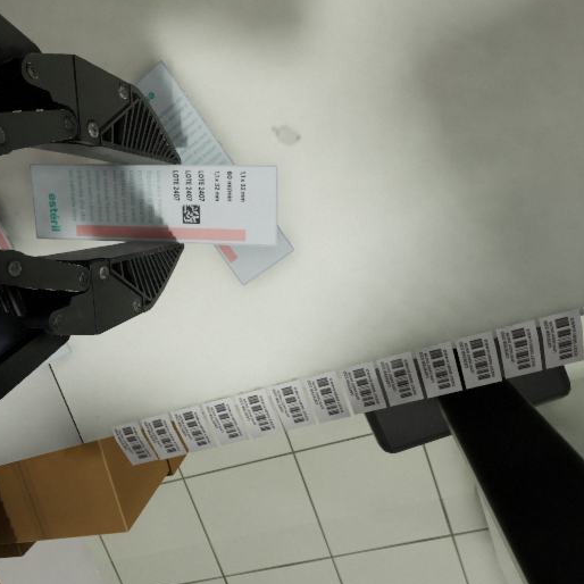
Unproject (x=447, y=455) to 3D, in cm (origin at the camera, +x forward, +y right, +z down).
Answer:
(141.0, 55.3, 58.0)

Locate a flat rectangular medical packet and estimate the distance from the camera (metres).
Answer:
(158, 197), 0.185 metres

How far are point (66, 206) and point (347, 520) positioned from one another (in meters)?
1.646

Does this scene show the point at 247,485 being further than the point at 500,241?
Yes

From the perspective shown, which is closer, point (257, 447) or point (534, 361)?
point (534, 361)

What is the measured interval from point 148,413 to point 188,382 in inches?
1.45

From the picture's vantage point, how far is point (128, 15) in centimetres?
20.9

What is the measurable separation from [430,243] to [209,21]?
169 millimetres

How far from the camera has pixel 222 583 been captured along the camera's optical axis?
1.663 meters

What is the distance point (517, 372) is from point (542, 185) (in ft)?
0.343

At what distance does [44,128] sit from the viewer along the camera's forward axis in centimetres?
10.2

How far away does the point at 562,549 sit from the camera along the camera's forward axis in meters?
0.456

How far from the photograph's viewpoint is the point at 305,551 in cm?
157.5

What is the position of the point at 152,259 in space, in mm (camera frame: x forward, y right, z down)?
(164, -58, -14)

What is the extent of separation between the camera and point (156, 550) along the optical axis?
1.673 meters

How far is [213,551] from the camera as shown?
163.5cm

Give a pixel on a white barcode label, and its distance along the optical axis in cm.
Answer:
(134,438), 26.4 cm

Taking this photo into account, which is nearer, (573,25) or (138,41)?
(573,25)

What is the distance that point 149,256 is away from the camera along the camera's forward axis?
161 millimetres
